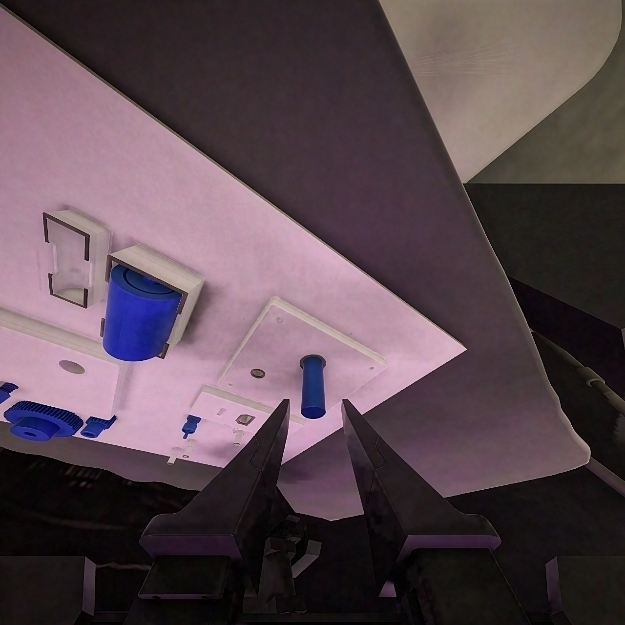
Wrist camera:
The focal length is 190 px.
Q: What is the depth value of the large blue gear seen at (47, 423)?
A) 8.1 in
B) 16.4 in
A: A)
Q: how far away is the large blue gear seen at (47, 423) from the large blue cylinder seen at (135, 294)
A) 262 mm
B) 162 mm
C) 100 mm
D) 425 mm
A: A)
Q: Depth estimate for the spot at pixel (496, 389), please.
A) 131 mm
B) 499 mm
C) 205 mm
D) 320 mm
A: C)
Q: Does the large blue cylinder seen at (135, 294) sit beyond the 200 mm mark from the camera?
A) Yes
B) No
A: B)
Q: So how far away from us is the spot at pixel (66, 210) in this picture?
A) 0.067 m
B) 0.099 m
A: B)
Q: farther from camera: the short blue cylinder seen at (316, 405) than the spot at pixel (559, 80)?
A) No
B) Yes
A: A)
